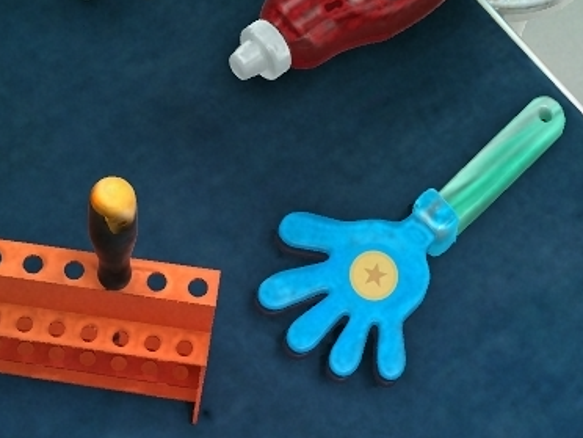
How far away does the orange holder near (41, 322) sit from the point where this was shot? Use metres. 1.15 metres
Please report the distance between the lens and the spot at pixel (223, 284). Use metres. 1.25 metres
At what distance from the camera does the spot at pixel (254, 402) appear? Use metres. 1.21 metres
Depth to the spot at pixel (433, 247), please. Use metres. 1.27 metres
